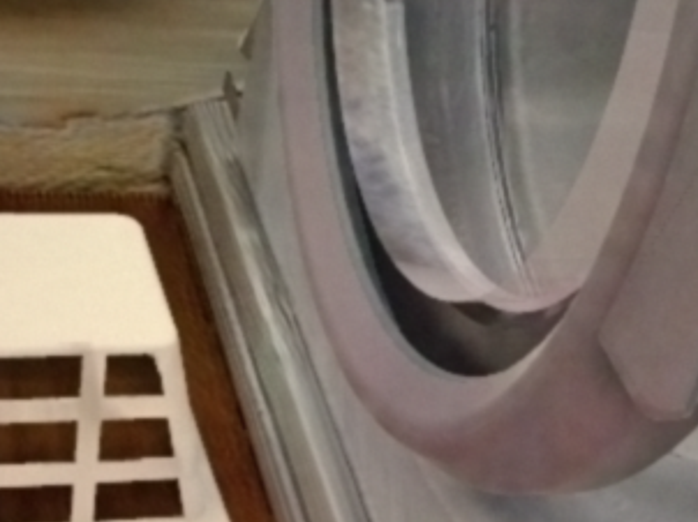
Distance of the white plastic basket at (70, 292) from the lens? Answer in a sentence.
I'd estimate 447 millimeters.
Depth of the surface at (578, 433) from the viewer? Answer in a sentence.
The surface at (578, 433) sits about 283 millimeters away.
does the surface at (639, 259) sit closer to the lens than the surface at (88, 379) does
yes
How much distance lies between the white plastic basket at (70, 292) and the surface at (694, 38), point to point? Answer in a sentence.
My estimate is 247 millimeters.
Can you tell how far the surface at (569, 393) is from the camera? Tell me briefly.
Depth: 275 millimeters.
